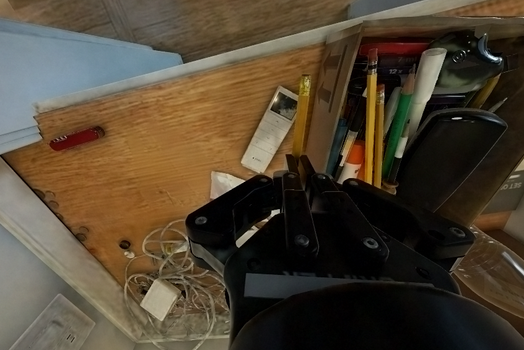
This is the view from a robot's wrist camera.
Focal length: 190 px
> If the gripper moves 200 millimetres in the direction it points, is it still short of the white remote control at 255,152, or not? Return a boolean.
False
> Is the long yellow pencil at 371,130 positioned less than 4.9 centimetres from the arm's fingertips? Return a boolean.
False
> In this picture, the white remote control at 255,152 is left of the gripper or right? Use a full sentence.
In this image, the white remote control at 255,152 sits on the gripper's left.
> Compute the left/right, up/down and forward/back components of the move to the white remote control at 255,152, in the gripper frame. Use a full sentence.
It's 40 millimetres to the left, 42 millimetres down and 126 millimetres forward in the gripper's frame.
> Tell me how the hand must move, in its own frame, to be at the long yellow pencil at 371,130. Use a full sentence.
It's 86 millimetres to the right, 18 millimetres up and 52 millimetres forward in the gripper's frame.
